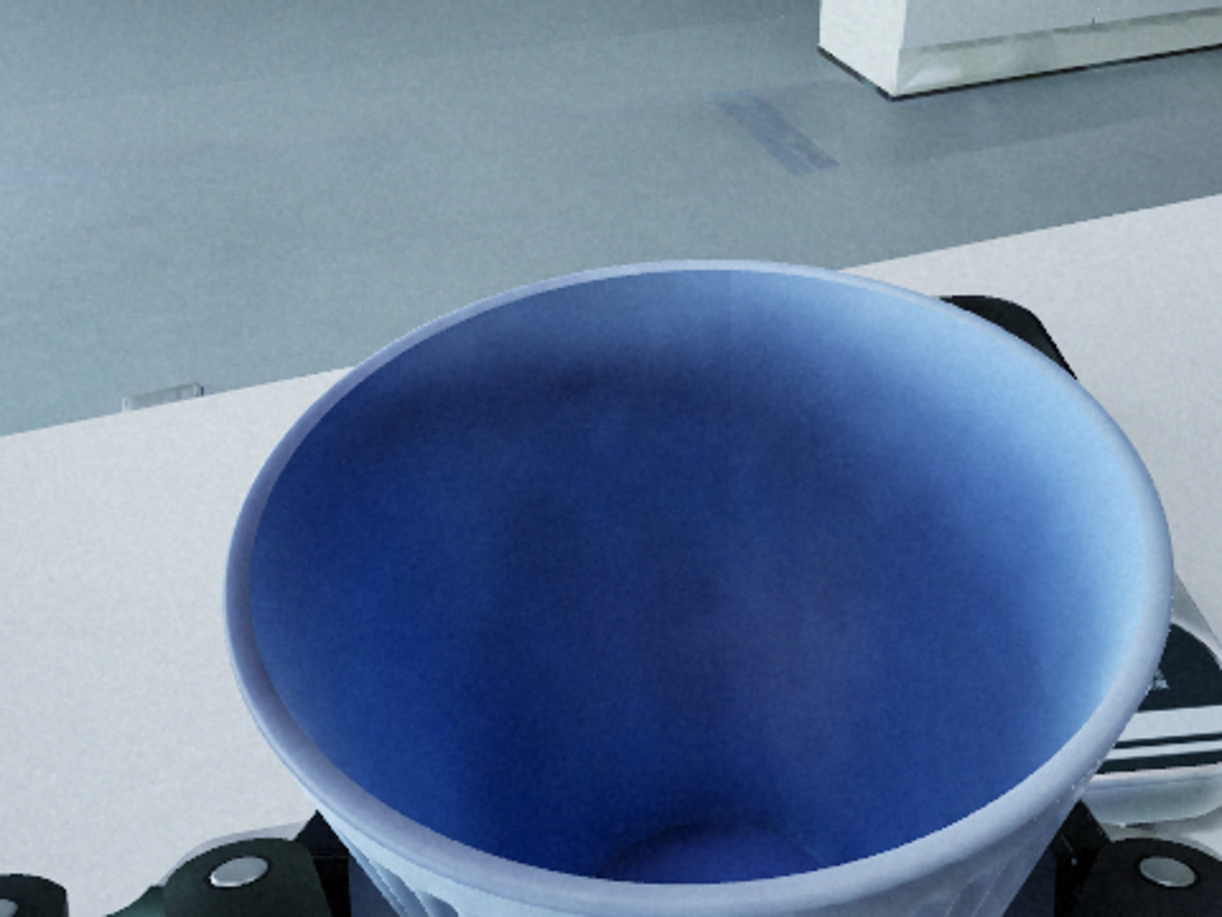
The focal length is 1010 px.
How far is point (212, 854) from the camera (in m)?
0.094
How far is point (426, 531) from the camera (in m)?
0.119
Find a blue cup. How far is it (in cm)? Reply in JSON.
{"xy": [533, 485], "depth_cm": 13.0}
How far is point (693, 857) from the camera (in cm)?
17.0
